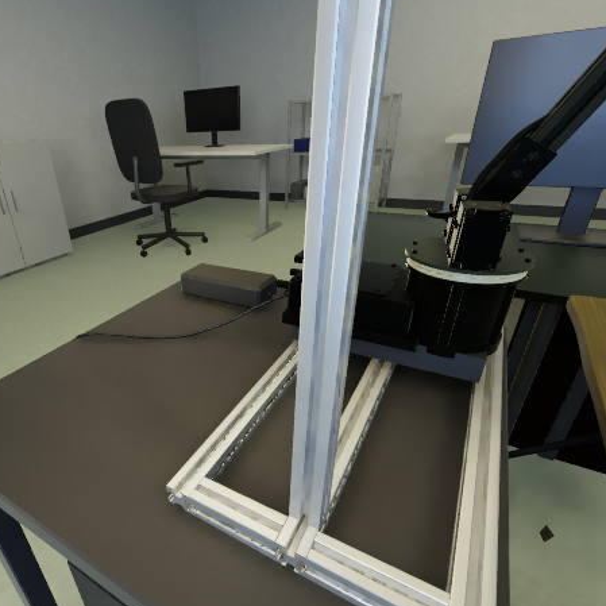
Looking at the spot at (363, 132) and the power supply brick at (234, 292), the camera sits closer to the spot at (363, 132).
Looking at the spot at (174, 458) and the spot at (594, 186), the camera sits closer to the spot at (174, 458).
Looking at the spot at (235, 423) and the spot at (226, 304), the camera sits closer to the spot at (235, 423).
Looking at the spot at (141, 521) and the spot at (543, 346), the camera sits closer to the spot at (141, 521).
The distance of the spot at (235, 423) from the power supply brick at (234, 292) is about 26.2 cm.
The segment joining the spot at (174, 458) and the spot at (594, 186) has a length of 124.6 cm.
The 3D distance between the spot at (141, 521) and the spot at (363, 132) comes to 26.1 cm.
